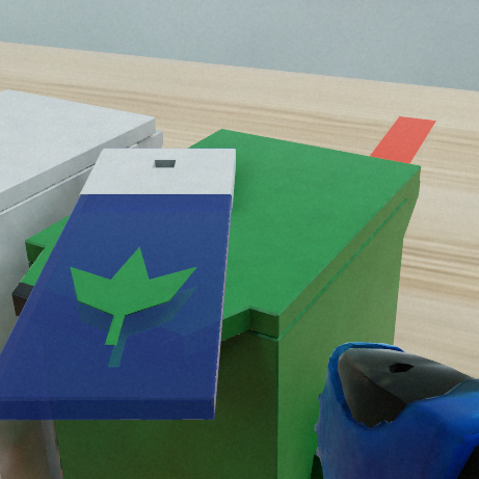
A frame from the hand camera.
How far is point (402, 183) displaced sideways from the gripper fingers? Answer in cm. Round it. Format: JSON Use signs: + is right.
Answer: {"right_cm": 4}
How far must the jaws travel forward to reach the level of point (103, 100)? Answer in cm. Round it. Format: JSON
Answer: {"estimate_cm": 36}
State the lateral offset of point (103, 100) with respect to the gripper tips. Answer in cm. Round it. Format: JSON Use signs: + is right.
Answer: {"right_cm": -8}
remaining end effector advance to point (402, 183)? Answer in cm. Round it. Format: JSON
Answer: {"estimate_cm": 5}
